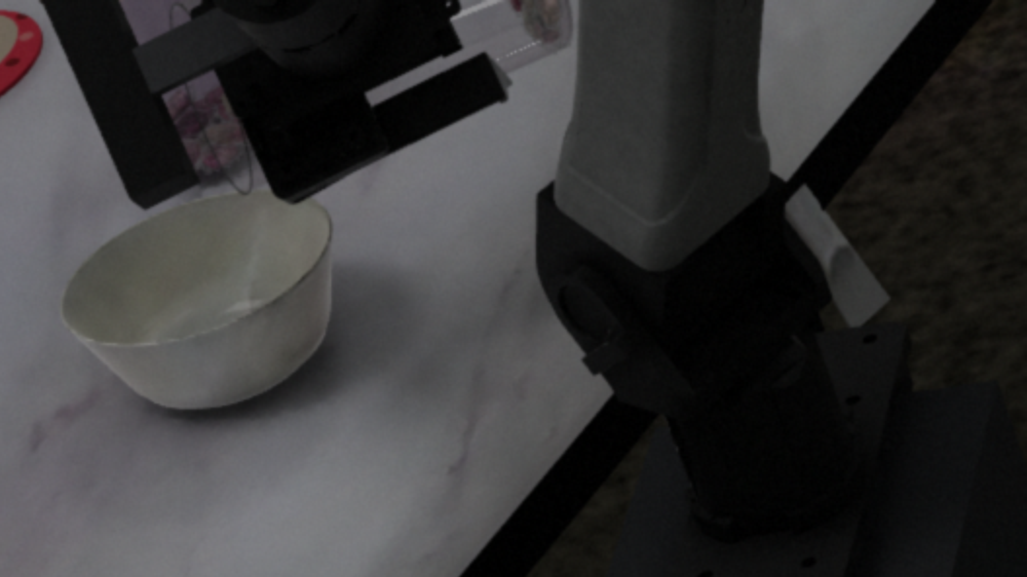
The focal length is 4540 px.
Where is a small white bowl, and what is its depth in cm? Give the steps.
Location: (244, 260)
Edge pixels: (84, 344), (330, 262)
Size in the image = sqrt((330 - 84)^2 + (344 - 262)^2) = 259 px
True size ≈ 10.8 cm
Distance = focal length * true size / size in the image = 4540 * 10.8 / 259 = 189.3 cm
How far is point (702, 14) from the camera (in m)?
1.523
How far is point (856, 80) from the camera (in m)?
1.955
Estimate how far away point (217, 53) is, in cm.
179.1
